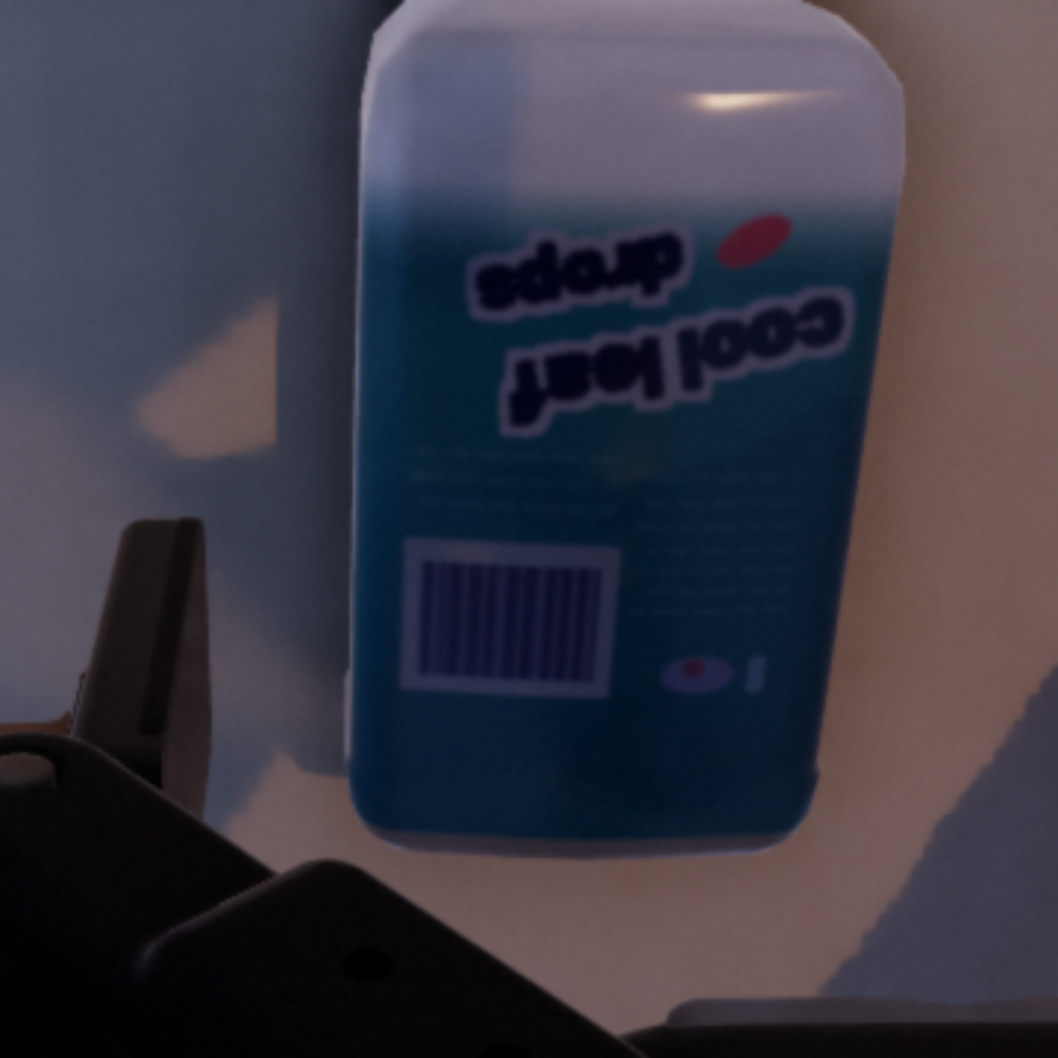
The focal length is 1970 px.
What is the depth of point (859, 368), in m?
0.22
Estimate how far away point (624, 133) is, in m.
0.20
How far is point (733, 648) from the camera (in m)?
0.23
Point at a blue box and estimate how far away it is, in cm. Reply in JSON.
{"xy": [518, 601], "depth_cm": 22.7}
